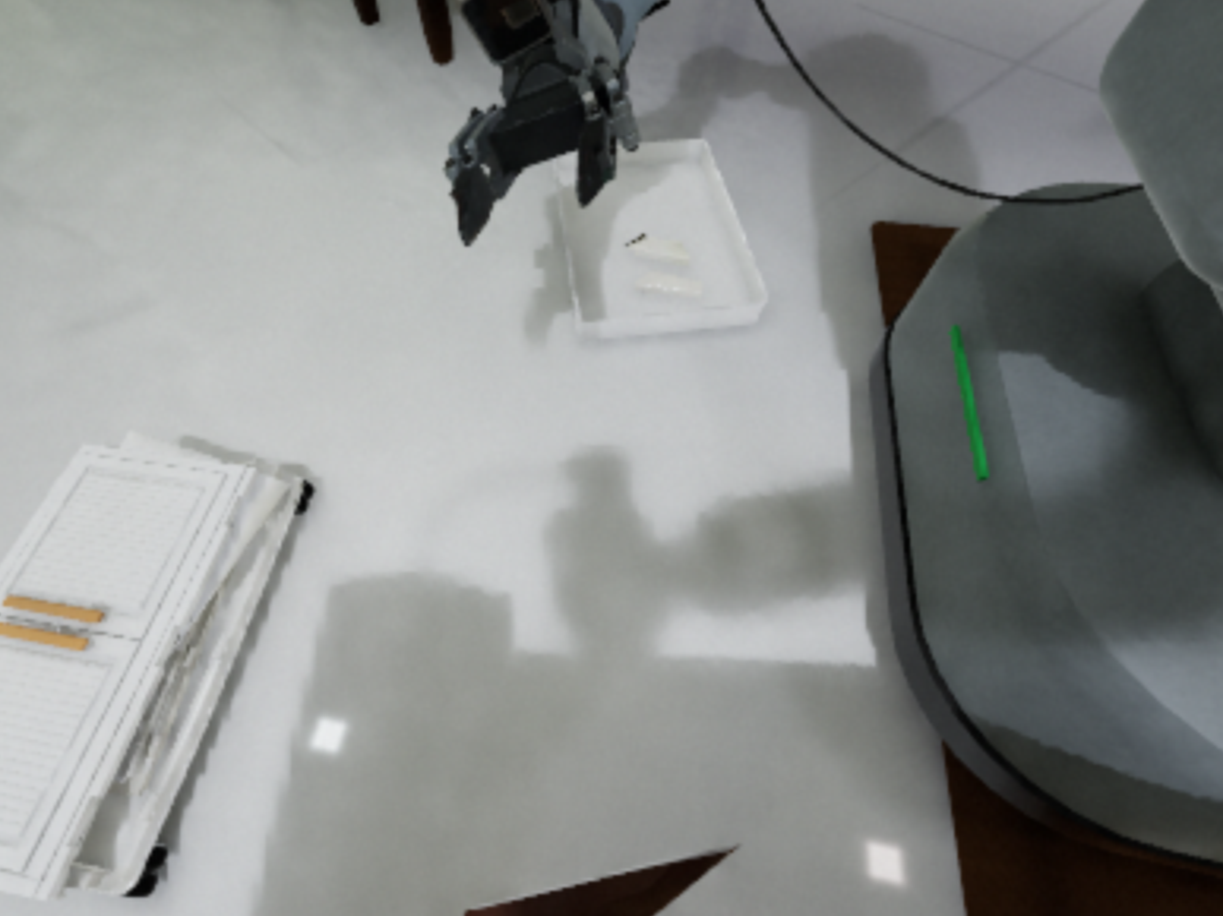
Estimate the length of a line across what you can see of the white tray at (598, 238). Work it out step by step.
True span ≈ 27.4 cm
Edges: (562, 251), (741, 227)
Span in pixels = √((741 − 562)² + (251 − 227)²) = 181 px
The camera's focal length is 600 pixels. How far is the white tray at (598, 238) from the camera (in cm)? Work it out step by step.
Distance = focal length × true span ÷ span in pixels = 600 × 27.4 ÷ 181 = 90.8 cm
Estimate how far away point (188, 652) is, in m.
0.566
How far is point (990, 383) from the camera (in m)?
0.486
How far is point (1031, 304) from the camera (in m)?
0.497
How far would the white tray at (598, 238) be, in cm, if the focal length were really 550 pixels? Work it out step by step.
Distance = focal length × true span ÷ span in pixels = 550 × 27.4 ÷ 181 = 83.3 cm
